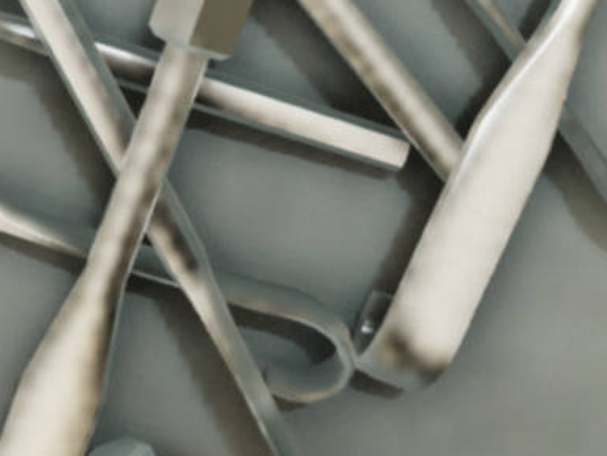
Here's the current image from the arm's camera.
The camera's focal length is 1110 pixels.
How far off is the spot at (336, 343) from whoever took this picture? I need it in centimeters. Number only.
14.3
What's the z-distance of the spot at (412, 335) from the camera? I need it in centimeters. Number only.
14.1
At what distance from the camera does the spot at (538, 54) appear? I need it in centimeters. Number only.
13.5
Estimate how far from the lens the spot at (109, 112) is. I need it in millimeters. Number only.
129
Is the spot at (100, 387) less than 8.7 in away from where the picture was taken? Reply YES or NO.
YES
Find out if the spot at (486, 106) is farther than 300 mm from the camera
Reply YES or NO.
NO
